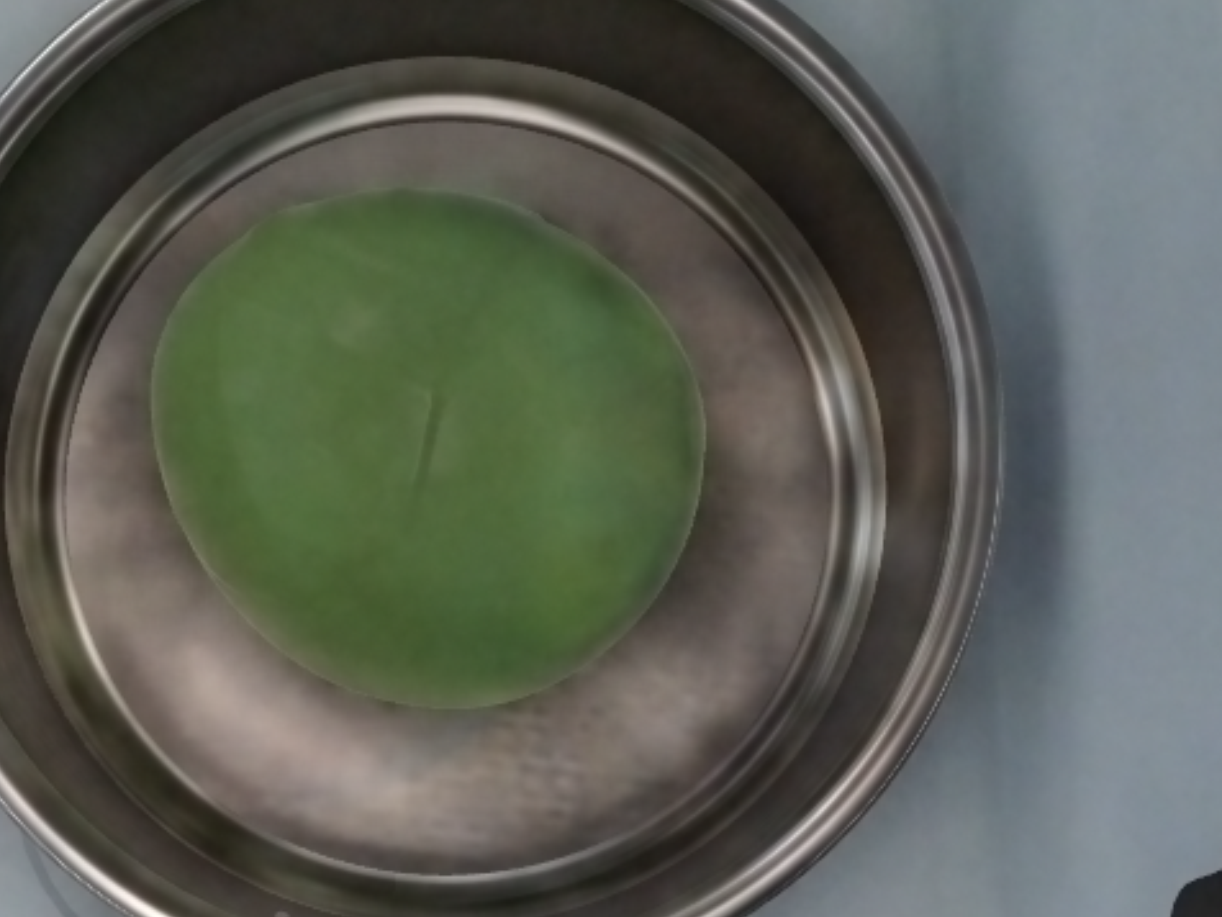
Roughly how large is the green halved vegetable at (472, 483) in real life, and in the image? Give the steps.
Real size: about 5.1 cm
Edges: (233, 244), (623, 634)
Size in pixels = sqrt((623 - 233)^2 + (634 - 244)^2) = 552 px
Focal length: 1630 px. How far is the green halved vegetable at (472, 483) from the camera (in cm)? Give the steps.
Distance from the camera = focal length * real size / size in pixels = 1630 * 5.1 / 552 = 15.1 cm
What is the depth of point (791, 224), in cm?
17.0
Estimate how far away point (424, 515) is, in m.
0.141
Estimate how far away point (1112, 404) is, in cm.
14.1
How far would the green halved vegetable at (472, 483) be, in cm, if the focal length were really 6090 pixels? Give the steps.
Distance from the camera = focal length * real size / size in pixels = 6090 * 5.1 / 552 = 56.3 cm
